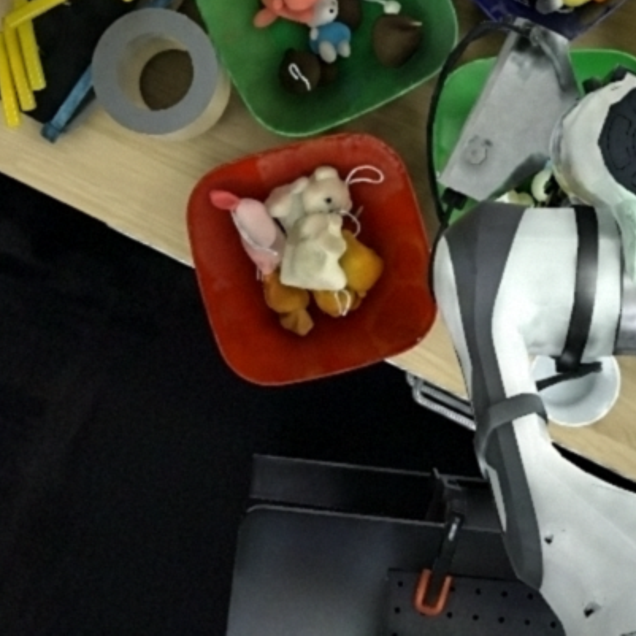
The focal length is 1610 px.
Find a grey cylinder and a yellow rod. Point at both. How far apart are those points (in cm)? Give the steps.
Grey cylinder: pixel (143, 26), depth ≈ 127.3 cm
Yellow rod: pixel (18, 73), depth ≈ 130.8 cm
Gap across the image ≈ 11.2 cm
Depth gap = 130.8 − 127.3 = 3.5 cm
Total distance = √(gap across the image² + depth gap²) = √(11.2² + 3.5²) = 11.7 cm
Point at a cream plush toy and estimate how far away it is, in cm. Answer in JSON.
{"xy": [298, 206], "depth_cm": 140.3}
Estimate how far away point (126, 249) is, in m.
2.315
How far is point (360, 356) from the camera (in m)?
1.378
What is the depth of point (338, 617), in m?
1.563
